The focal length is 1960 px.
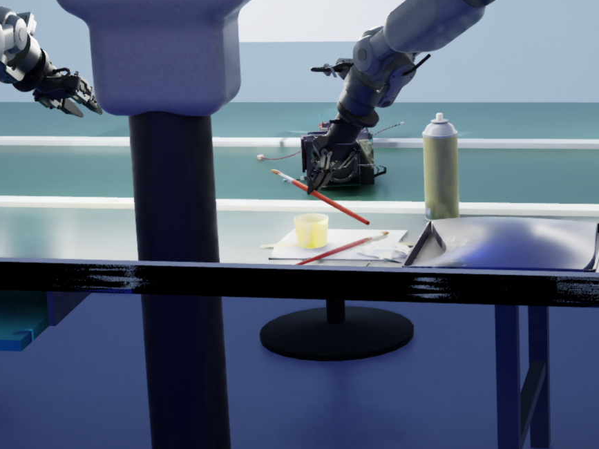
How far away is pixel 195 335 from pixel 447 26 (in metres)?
0.630

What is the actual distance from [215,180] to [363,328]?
116.4cm

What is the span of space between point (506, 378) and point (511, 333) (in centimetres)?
9.0

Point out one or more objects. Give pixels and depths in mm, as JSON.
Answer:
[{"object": "spray can", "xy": [445, 153], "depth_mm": 3542}, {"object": "thin brush", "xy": [341, 249], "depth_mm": 3410}, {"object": "yellow cup", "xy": [309, 234], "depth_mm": 3430}, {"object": "crumpled white cloth", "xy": [399, 253], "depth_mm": 3360}]

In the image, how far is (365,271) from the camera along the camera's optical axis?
8.237ft

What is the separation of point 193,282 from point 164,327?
541 mm

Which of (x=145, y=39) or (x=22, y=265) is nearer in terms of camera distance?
(x=22, y=265)

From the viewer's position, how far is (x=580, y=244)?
329.2cm

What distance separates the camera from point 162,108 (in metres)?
2.998

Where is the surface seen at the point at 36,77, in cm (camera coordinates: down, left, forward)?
(-24.6, 43.9, 327.1)

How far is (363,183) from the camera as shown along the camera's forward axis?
386.4 centimetres

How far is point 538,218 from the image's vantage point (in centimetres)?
346.1

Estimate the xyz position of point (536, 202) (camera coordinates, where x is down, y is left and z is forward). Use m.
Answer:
(-0.041, -0.445, 3.686)

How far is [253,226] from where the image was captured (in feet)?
11.844

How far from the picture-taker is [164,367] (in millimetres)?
3122

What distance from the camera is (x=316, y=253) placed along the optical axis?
340.7 centimetres

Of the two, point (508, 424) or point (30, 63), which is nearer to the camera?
point (30, 63)
